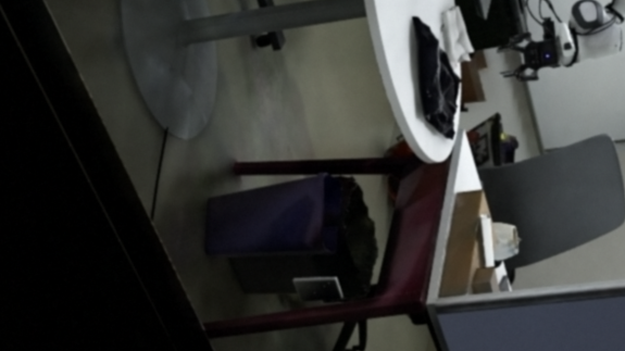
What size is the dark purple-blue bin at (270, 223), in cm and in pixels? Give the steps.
Actual size: about 38.8 cm
Edge pixels: (206, 216), (339, 213)
Apparent size = sqrt((339 - 206)^2 + (216 - 213)^2) = 133 px
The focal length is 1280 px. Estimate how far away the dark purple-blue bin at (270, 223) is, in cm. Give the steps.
Depth = focal length * actual size / apparent size = 1280 * 38.8 / 133 = 373.4 cm
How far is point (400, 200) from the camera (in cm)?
365.5
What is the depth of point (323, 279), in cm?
322.7
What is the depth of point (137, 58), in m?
3.417
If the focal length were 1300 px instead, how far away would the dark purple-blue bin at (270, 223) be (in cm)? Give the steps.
Depth = focal length * actual size / apparent size = 1300 * 38.8 / 133 = 379.2 cm
